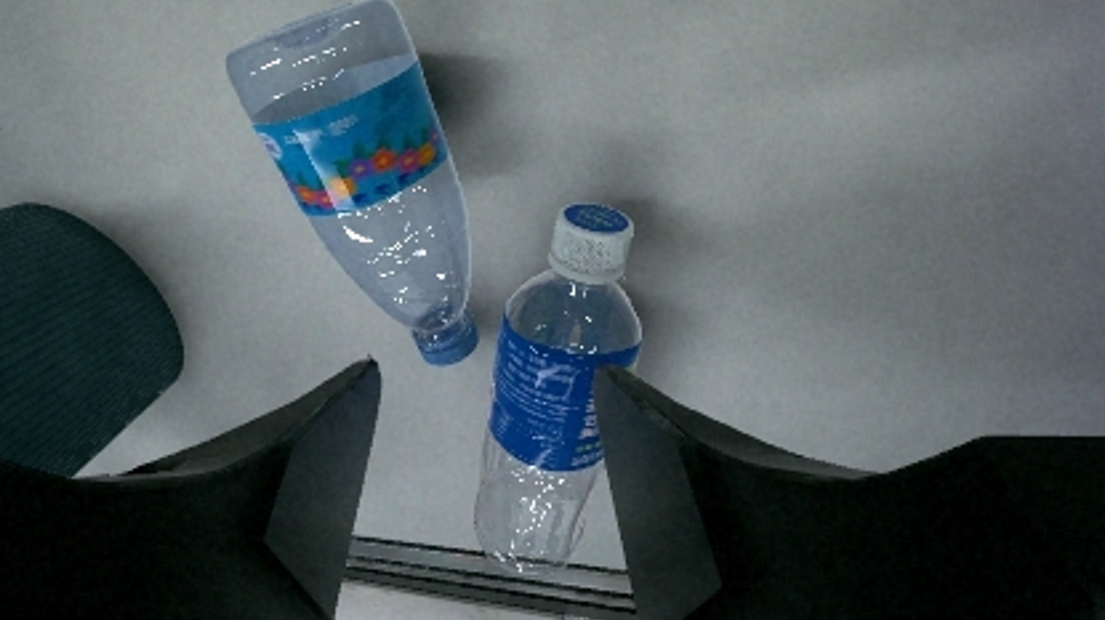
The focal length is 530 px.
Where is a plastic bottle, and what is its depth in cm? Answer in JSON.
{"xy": [315, 89], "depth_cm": 17.3}
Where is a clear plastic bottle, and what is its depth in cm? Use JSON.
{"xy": [541, 538], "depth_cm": 27.3}
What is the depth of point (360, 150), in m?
0.186
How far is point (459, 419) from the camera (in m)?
0.340
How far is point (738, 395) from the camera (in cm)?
26.4
